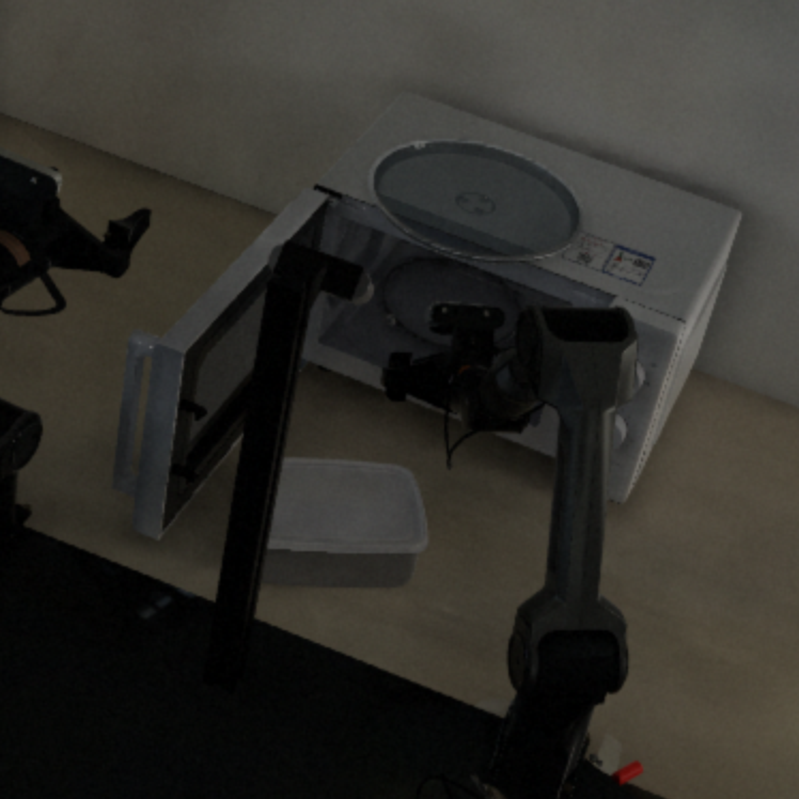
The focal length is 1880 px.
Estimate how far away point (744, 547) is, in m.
2.10
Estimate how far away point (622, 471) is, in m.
2.06
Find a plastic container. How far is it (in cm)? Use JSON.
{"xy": [325, 575], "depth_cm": 190.0}
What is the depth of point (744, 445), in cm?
225.5
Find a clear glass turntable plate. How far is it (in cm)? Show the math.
Location: (505, 218)
Endpoints: (369, 174), (582, 227)
Size in pixels = sqrt((582 - 369)^2 + (227 - 174)^2) = 219 px
True size: about 24.2 cm
Distance = focal length * true size / size in pixels = 1880 * 24.2 / 219 = 207.7 cm
